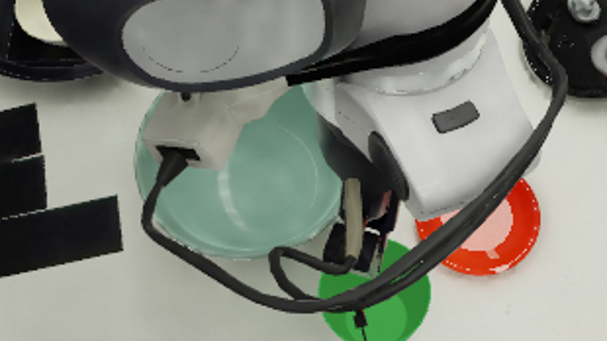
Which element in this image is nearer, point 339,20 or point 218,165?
point 339,20

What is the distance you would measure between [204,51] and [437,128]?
10.9 centimetres

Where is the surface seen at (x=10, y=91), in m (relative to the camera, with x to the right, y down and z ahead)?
(-0.258, -0.070, 0.723)

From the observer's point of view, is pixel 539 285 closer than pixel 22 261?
Yes

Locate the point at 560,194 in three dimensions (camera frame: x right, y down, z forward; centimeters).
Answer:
(20.9, 2.0, 63.3)

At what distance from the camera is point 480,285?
61.1 cm

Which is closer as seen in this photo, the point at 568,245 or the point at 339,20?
the point at 339,20

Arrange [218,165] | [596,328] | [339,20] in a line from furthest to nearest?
[596,328] > [218,165] > [339,20]

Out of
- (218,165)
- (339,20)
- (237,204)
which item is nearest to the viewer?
(339,20)

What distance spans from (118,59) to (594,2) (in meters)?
0.493

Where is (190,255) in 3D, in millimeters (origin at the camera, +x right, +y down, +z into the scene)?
(-46, 35, 328)

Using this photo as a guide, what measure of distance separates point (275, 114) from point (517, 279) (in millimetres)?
235

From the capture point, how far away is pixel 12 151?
2.293 ft

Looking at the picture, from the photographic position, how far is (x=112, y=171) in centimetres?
68.2

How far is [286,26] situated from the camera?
0.906 ft

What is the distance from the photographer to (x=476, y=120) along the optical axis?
0.340 meters

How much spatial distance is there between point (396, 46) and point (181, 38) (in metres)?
0.087

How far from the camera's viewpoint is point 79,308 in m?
0.638

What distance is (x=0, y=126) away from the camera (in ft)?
2.329

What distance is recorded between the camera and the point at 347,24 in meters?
0.287

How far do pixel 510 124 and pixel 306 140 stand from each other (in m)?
0.324

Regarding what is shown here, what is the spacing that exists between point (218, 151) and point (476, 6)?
0.447ft

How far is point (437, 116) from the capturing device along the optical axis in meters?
0.336
